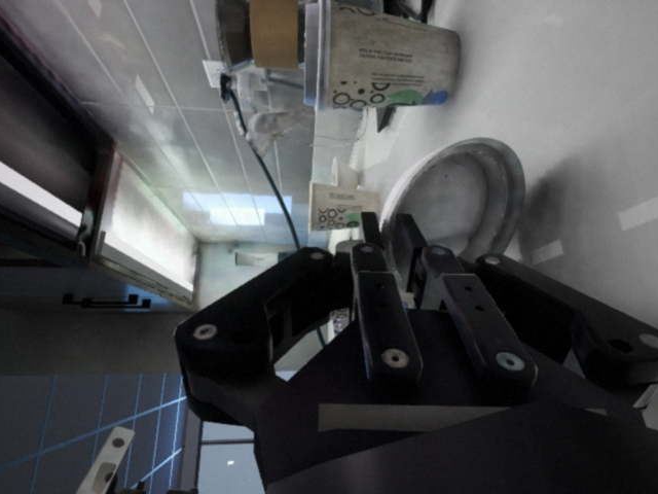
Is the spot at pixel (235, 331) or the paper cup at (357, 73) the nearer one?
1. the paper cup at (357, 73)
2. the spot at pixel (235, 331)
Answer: 2
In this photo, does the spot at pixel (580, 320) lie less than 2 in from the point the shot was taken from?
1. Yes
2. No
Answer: 2
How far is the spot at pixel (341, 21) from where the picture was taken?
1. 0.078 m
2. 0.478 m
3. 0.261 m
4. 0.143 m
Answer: 3
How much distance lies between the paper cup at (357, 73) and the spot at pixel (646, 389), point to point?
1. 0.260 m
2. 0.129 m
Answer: 1
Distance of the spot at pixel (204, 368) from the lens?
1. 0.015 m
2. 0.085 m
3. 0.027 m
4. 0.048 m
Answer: 2
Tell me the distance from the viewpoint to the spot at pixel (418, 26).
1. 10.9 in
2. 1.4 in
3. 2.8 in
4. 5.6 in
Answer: 1
